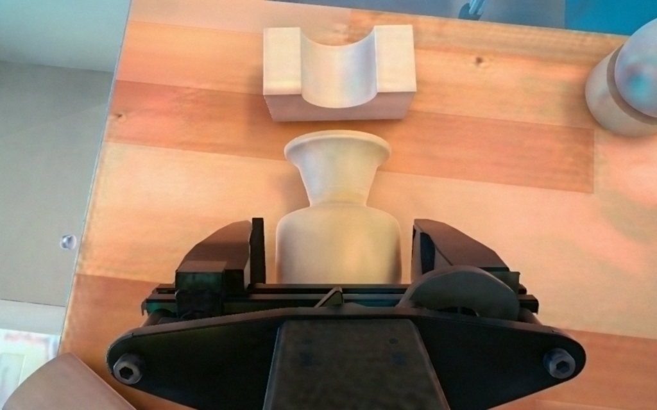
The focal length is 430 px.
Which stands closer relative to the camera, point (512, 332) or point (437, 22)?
point (512, 332)

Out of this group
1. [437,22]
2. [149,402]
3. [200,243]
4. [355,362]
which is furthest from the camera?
[437,22]

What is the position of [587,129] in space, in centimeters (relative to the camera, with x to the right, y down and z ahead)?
(11.8, -3.4, 19.8)

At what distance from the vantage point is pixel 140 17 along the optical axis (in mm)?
208

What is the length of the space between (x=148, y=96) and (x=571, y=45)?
200mm

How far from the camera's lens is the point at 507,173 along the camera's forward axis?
0.19 metres

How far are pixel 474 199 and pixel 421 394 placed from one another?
0.455 ft

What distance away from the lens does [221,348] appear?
0.09m

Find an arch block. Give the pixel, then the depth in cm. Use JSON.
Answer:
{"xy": [330, 75], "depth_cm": 18.6}

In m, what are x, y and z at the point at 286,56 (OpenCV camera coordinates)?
(-0.017, -0.059, 0.172)

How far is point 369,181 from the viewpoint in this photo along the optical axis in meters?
0.17

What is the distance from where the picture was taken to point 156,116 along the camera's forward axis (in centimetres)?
19.9

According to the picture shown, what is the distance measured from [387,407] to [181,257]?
14.4cm

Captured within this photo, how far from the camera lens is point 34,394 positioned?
151mm

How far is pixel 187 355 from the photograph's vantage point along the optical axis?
92mm

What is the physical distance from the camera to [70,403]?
15.3 cm

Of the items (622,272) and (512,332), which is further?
(622,272)
